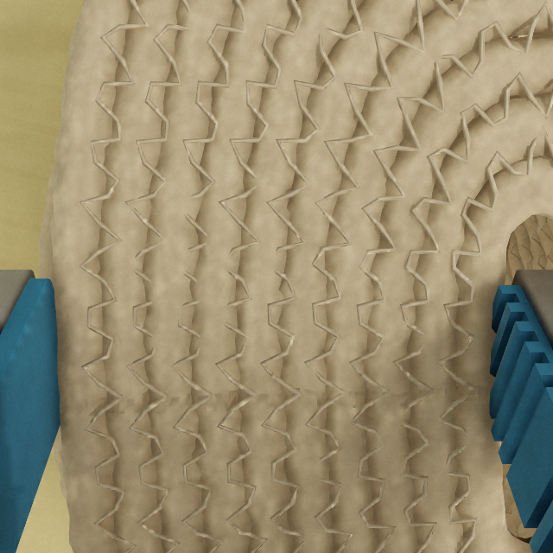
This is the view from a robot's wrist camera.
the surface at [301, 132] depth from viewpoint: 3 in
3D distance between the surface at [301, 132] and the surface at [492, 150]: 1 in
the surface at [403, 382] depth: 4 in
range to the surface at [150, 173]: 4 in
Distance (the surface at [176, 521], the surface at [424, 290]): 2 in
measured depth of the surface at [551, 479]: 3 in
